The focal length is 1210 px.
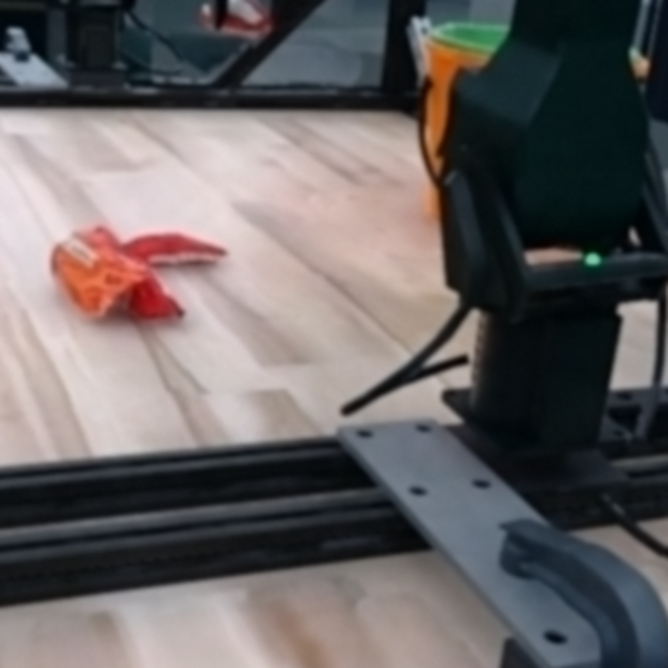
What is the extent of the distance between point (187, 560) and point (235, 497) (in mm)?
61

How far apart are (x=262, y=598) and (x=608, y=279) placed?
0.191 metres

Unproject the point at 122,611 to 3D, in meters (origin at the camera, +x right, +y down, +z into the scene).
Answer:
(-0.078, 0.103, 0.442)

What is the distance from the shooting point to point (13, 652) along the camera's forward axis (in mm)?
413

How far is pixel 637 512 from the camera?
0.540 m

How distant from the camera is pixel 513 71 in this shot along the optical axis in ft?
1.624

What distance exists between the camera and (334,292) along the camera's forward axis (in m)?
0.810

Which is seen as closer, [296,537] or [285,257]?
[296,537]

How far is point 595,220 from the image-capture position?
514 millimetres

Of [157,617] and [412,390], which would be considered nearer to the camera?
[157,617]

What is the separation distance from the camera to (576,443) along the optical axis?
0.521m

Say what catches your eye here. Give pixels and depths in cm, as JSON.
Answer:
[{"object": "orange candy", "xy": [95, 272], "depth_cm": 71.9}, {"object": "red candy", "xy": [159, 255], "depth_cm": 81.5}]

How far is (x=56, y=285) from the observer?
761 millimetres

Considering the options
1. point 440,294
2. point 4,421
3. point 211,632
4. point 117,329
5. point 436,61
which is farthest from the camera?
point 436,61

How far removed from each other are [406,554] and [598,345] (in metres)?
0.118

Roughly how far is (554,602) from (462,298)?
136 mm

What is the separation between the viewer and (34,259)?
32.17 inches

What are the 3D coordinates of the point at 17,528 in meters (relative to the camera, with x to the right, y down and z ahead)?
(-0.130, 0.080, 0.490)
